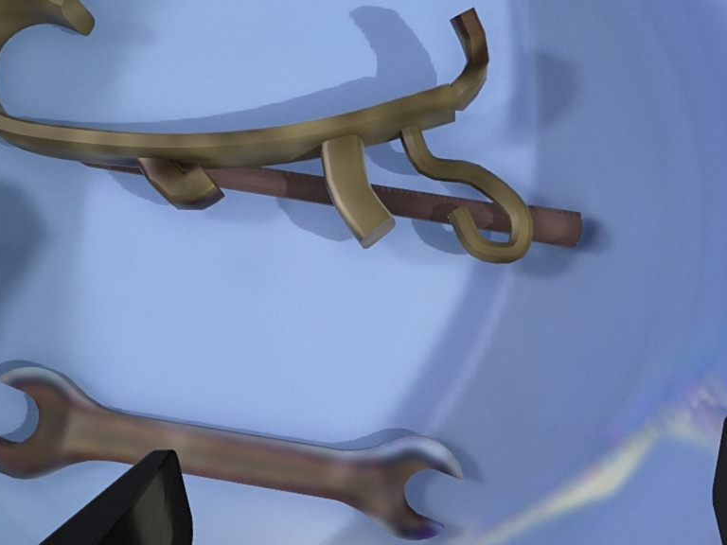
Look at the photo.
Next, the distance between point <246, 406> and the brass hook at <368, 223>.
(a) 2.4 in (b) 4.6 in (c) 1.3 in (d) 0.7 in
a
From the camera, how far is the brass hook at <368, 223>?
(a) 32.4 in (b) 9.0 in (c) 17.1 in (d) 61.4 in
b
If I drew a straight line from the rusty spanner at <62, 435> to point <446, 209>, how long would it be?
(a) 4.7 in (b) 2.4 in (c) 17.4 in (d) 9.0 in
a
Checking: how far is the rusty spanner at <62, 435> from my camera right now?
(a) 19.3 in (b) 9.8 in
b
